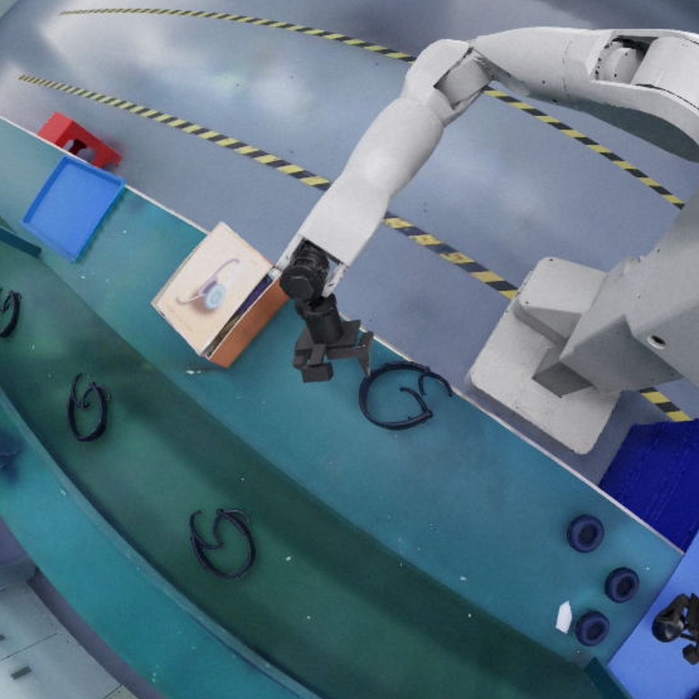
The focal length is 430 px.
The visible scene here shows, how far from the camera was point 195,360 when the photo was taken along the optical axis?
0.964 meters

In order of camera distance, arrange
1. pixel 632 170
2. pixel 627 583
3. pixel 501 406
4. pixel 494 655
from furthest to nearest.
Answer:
pixel 632 170, pixel 501 406, pixel 494 655, pixel 627 583

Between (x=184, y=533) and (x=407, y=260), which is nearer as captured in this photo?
(x=184, y=533)

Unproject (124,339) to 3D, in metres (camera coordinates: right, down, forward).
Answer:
(-0.584, -0.039, 1.013)

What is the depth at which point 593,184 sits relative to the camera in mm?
1687

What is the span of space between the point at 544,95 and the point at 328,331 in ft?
1.550

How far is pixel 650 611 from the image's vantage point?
2.212 ft

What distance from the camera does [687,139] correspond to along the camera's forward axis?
0.928ft

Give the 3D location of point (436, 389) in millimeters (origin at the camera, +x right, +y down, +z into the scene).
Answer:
(178, 82, 866)

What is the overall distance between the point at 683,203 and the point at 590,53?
192.4 centimetres

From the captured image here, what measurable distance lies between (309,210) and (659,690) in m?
2.129

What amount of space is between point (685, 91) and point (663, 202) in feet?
6.233

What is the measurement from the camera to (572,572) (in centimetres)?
73.7

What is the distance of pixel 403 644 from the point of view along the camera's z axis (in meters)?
0.767

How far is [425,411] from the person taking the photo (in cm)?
79.2

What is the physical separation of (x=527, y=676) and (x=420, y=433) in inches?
24.73

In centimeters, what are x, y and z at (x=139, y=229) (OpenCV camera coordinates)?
(-58.5, -34.5, 107.7)

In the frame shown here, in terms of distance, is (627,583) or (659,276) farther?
(627,583)

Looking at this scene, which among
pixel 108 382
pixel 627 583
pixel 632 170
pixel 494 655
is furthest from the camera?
pixel 632 170

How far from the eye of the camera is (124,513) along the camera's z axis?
0.927m

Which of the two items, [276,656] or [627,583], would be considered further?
[276,656]

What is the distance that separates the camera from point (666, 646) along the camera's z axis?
0.641m

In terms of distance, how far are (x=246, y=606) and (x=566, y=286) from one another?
1.253m
